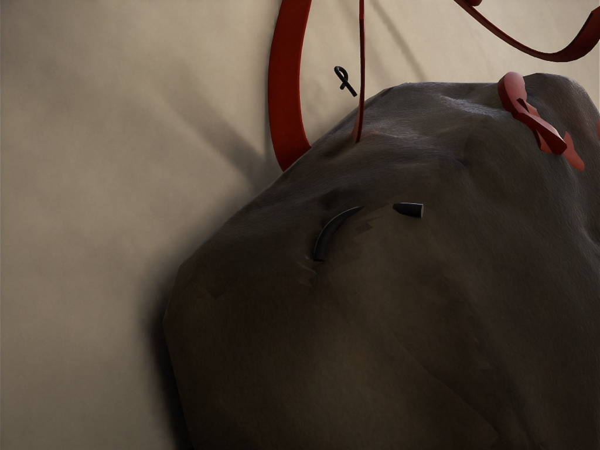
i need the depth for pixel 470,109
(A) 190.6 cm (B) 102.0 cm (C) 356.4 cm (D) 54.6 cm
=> (D)
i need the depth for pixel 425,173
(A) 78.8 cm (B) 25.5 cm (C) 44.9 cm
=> (C)
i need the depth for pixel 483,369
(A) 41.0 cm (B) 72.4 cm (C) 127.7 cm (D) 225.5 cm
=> (A)
